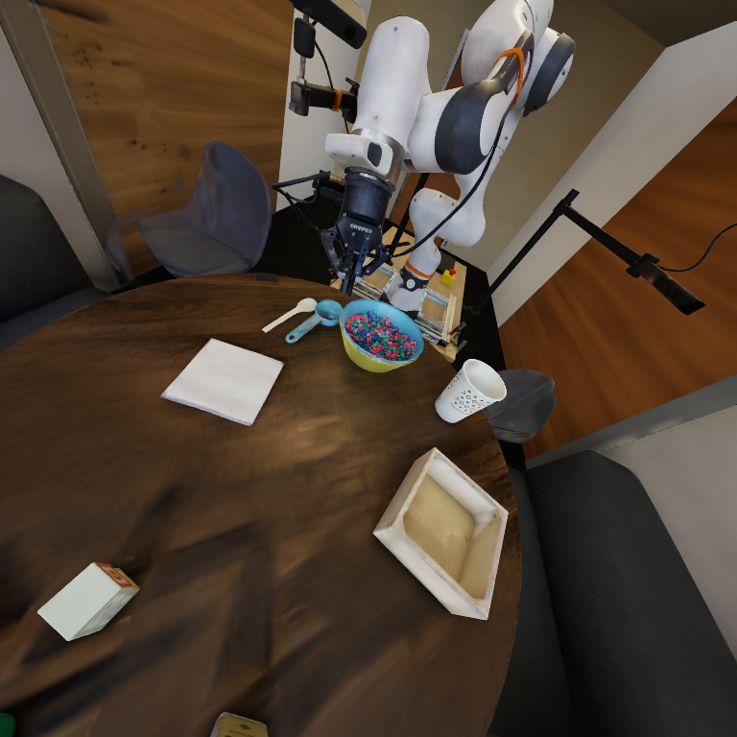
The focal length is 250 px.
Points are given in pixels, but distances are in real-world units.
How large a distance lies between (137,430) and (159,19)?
2.136m

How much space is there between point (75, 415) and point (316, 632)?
0.364 m

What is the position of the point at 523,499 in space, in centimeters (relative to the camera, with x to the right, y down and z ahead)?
(76.3, 64.5, 121.7)

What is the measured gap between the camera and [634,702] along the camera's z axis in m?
0.692

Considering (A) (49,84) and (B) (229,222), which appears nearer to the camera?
(A) (49,84)

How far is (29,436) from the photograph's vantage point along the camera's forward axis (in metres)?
0.265

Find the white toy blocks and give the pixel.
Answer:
(68, 612)

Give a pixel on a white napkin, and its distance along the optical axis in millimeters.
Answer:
(203, 383), 362 millimeters

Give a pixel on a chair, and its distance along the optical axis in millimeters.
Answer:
[233, 205], 1659 millimeters

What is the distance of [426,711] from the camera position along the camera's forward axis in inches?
9.70

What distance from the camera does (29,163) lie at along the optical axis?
3.363 ft

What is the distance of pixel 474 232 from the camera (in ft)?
2.555

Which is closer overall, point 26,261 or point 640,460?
point 26,261

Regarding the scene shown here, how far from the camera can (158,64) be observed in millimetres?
1287

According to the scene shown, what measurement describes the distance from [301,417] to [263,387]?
0.079 m

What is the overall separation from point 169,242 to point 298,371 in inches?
60.97

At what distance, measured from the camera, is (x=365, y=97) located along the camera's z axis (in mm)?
338

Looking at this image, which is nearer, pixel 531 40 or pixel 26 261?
pixel 531 40

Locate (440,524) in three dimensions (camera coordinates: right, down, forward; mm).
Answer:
(105, 226, 358)

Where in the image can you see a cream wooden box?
[452,540]

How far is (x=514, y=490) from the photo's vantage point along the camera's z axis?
123.1 cm

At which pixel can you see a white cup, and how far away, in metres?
(470, 389), 0.414 metres

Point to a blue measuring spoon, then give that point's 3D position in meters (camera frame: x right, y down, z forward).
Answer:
(329, 308), at (-0.087, -0.134, 0.554)
